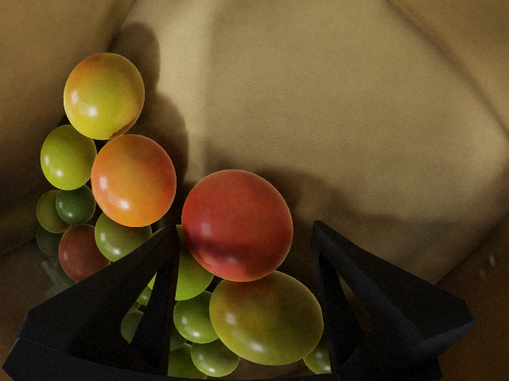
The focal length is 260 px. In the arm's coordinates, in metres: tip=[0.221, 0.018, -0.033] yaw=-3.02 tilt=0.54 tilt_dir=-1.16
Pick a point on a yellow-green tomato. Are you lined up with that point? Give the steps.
Yellow-green tomato: at (91, 106)
Going straight down, the gripper lands at: (253, 223)
Offset right in the picture ≈ -0.068 m
Offset up in the picture ≈ 0.062 m
Picture right, in the arm's axes = (cos(yaw), sin(yaw)) = (cos(-3.02), sin(-3.02)) = (-0.993, -0.121)
Picture up, in the arm's axes = (-sin(yaw), cos(yaw)) = (0.121, -0.993)
Move = offset right × picture right + offset up × picture up = -0.068 × (-0.993, -0.121) + 0.062 × (0.121, -0.993) = (0.075, -0.053) m
Goal = tip + move = (0.221, 0.018) + (0.075, -0.053) = (0.296, -0.035) m
Length of the move = √(0.075² + (-0.053)²) = 0.092 m
Lined up (within 0.02 m)? 0.092 ≥ 0.02, so no
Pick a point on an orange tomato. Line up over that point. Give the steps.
Orange tomato: at (133, 197)
Going straight down, the gripper lands at: (253, 223)
Offset right in the picture ≈ -0.049 m
Offset up in the picture ≈ 0.018 m
Picture right, in the arm's axes = (cos(yaw), sin(yaw)) = (cos(-3.02), sin(-3.02)) = (-0.993, -0.121)
Picture up, in the arm's axes = (-sin(yaw), cos(yaw)) = (0.121, -0.993)
Move = offset right × picture right + offset up × picture up = -0.049 × (-0.993, -0.121) + 0.018 × (0.121, -0.993) = (0.051, -0.012) m
Goal = tip + move = (0.221, 0.018) + (0.051, -0.012) = (0.272, 0.006) m
Length of the move = √(0.051² + (-0.012)²) = 0.052 m
Already lined up (within 0.02 m)? 0.052 ≥ 0.02, so no
